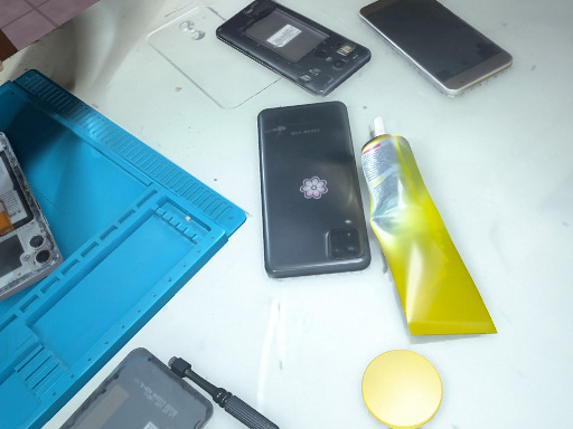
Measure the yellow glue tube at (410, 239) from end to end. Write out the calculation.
Real size ≈ 15.3 cm
Edge pixels: (365, 144), (455, 335)
Size in the image = √((455 − 365)² + (335 − 144)²) = 211 px
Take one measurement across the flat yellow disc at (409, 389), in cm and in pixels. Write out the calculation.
Real size ≈ 5.0 cm
Edge pixels: (361, 389), (442, 389)
Size in the image = 442 − 361 = 81 px
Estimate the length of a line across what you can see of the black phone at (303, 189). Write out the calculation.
Real size ≈ 7.6 cm
Edge pixels: (260, 194), (358, 184)
Size in the image = √((358 − 260)² + (194 − 184)²) = 99 px
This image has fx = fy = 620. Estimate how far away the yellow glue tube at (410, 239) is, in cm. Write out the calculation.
Depth = focal length × real size ÷ size in the image = 620 × 15.3 ÷ 211 = 45.0 cm
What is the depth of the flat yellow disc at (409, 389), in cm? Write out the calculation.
Depth = focal length × real size ÷ size in the image = 620 × 5.0 ÷ 81 = 38.3 cm
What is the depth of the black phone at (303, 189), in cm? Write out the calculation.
Depth = focal length × real size ÷ size in the image = 620 × 7.6 ÷ 99 = 47.6 cm
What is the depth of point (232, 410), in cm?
38.6
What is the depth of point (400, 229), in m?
0.431
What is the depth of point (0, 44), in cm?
131.1
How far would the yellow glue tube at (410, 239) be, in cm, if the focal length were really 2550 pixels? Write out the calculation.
Depth = focal length × real size ÷ size in the image = 2550 × 15.3 ÷ 211 = 184.9 cm
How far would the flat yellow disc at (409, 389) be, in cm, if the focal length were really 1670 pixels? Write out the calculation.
Depth = focal length × real size ÷ size in the image = 1670 × 5.0 ÷ 81 = 103.1 cm
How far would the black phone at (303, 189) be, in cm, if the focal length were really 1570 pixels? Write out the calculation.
Depth = focal length × real size ÷ size in the image = 1570 × 7.6 ÷ 99 = 120.5 cm
